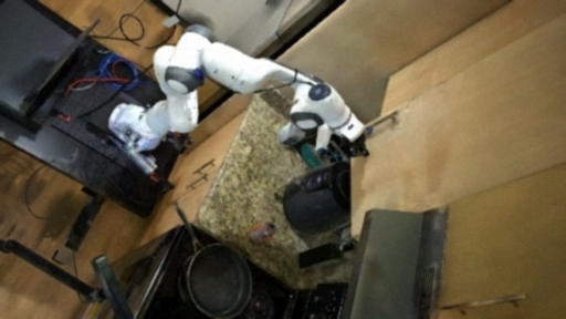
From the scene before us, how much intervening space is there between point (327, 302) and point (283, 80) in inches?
34.40

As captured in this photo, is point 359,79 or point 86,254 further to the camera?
point 86,254

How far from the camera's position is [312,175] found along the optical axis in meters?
2.207

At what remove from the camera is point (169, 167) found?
7.093 ft

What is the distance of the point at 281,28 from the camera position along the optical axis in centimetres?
220.0

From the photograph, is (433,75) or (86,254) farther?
(86,254)

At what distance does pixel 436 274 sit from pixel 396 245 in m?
0.132

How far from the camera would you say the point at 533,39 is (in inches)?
53.03

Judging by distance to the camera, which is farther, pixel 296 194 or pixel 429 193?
pixel 296 194

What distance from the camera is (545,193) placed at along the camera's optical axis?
115.5 cm

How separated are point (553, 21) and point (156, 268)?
1506 millimetres

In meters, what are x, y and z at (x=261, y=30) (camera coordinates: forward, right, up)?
(2.526, -0.108, 0.648)

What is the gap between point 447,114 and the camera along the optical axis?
4.951ft

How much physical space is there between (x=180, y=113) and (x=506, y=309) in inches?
46.62

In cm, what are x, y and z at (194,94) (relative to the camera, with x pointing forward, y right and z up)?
(181.0, -32.1, 23.3)

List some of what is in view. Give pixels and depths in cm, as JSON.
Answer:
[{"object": "can", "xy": [266, 230], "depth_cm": 206.2}, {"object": "black air fryer", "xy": [324, 186], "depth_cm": 211.8}, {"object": "black frying pan", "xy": [220, 270], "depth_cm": 192.9}]

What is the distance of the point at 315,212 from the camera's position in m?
2.163

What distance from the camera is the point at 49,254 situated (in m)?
2.508
